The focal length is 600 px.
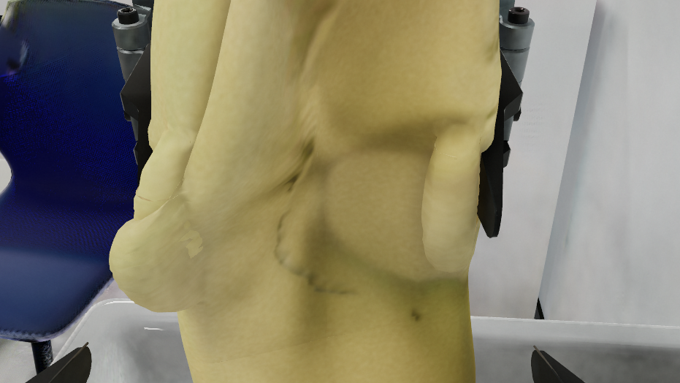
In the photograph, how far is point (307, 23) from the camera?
0.099m

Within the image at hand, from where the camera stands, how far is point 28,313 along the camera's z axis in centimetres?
93.6

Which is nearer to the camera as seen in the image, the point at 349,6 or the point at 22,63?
the point at 349,6

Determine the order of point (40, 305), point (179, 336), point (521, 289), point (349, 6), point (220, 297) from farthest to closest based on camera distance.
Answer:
point (521, 289) > point (40, 305) > point (179, 336) > point (220, 297) > point (349, 6)

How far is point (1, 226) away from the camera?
1.167 metres

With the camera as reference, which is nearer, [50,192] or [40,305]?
[40,305]

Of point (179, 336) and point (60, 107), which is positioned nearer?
point (179, 336)

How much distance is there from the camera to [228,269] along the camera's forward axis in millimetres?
122

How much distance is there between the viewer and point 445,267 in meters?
0.123

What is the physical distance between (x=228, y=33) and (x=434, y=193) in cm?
4.7

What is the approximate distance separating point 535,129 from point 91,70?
0.868 metres

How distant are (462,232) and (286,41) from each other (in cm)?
4.9

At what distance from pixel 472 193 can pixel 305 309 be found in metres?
0.048

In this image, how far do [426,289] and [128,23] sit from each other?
0.102 metres

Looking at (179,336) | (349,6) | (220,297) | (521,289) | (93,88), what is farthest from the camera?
(521,289)

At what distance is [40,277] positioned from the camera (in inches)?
39.48

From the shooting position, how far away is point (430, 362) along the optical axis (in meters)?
0.146

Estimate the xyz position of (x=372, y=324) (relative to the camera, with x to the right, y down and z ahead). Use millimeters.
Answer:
(8, 31, 141)

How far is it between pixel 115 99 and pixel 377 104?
1157mm

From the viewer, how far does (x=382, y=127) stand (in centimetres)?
12.0

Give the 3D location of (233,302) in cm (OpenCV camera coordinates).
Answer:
(-2.2, 2.3, 12.7)

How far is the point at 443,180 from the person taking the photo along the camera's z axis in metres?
0.112

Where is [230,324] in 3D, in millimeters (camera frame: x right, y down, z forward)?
(-24, 29, 129)
